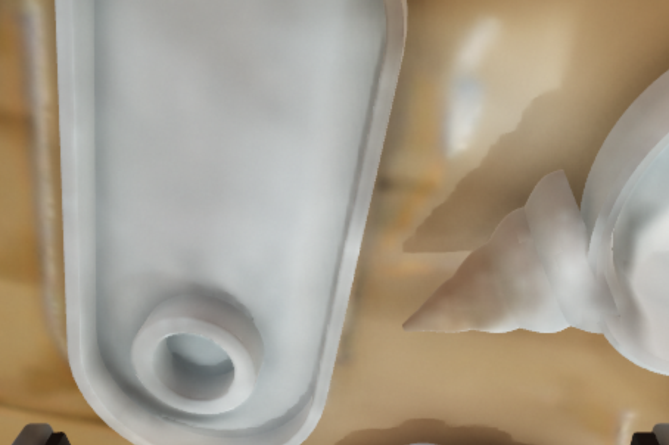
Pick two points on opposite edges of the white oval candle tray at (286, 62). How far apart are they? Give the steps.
Actual size ≈ 7.0 cm
Edge pixels: (60, 141), (384, 141)
Size in the image = 384 - 60 = 324 px
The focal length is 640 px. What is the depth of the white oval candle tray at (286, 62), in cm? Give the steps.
Depth = focal length × actual size / size in the image = 640 × 7.0 / 324 = 13.8 cm
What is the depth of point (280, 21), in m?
0.13
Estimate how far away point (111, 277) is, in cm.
16.6
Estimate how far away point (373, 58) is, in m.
0.14
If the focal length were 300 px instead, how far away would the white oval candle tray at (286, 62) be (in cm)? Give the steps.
Depth = focal length × actual size / size in the image = 300 × 7.0 / 324 = 6.5 cm
